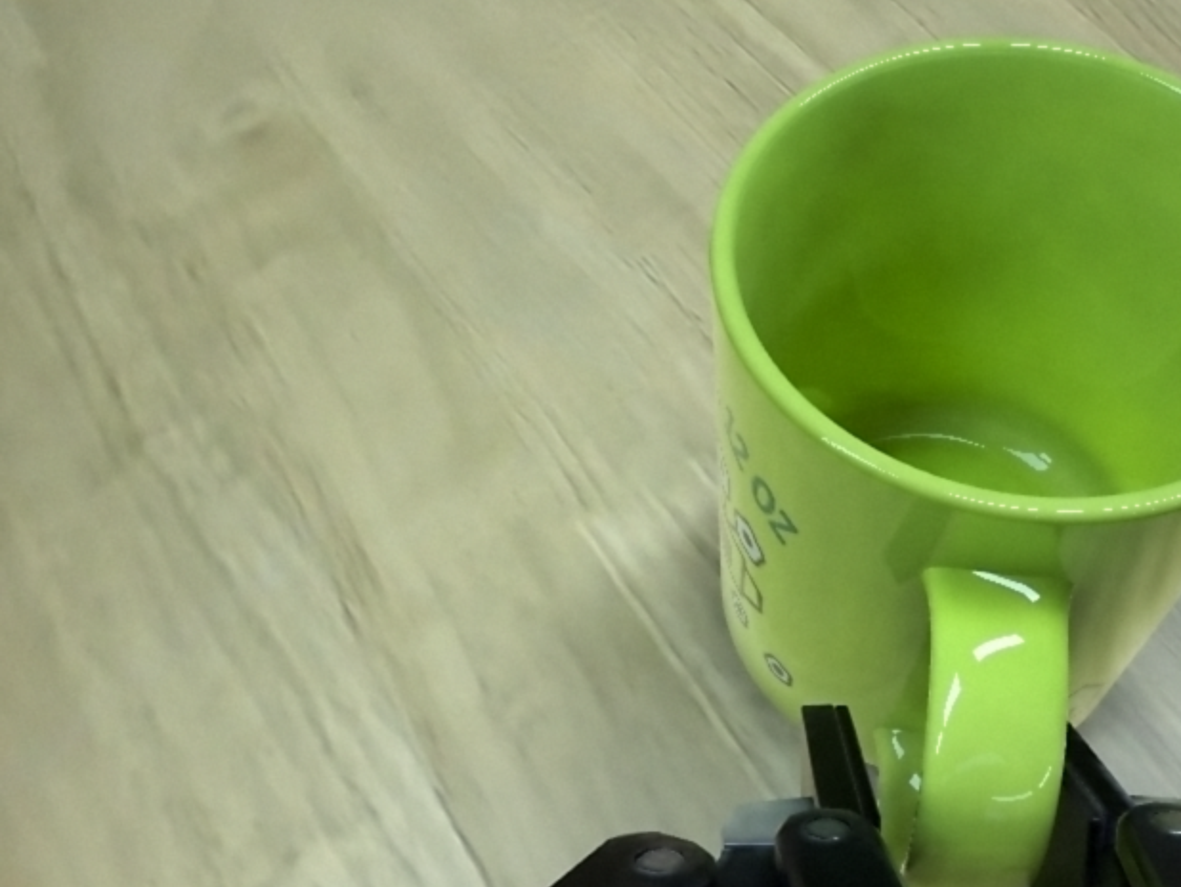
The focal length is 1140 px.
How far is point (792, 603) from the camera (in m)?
0.18
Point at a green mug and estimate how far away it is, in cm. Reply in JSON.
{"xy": [946, 515], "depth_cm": 13.6}
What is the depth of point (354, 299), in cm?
27.3
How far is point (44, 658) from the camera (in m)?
0.23
